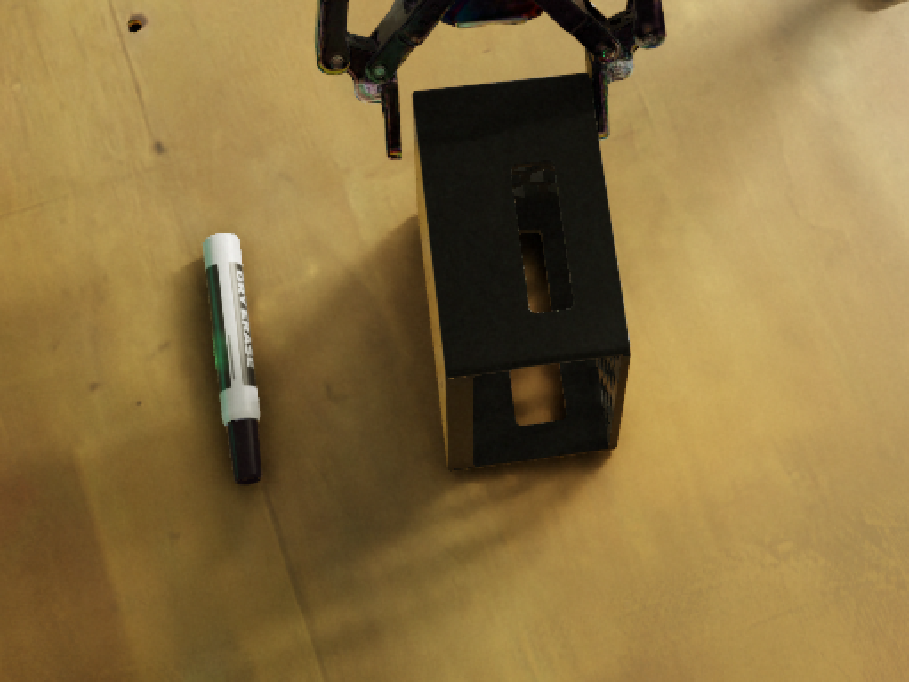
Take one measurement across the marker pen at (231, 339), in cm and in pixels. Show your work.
Actual size ≈ 9.2 cm
Endpoints: (220, 233), (241, 420)
Size in the image = √((241 − 220)² + (420 − 233)²) = 188 px
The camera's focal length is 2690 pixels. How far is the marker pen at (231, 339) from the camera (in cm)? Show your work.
Depth = focal length × actual size / size in the image = 2690 × 9.2 / 188 = 131.6 cm
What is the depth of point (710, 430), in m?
1.268
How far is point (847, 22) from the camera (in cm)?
137.7
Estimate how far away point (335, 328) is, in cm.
127.0
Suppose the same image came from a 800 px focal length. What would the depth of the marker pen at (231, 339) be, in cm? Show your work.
Depth = focal length × actual size / size in the image = 800 × 9.2 / 188 = 39.1 cm
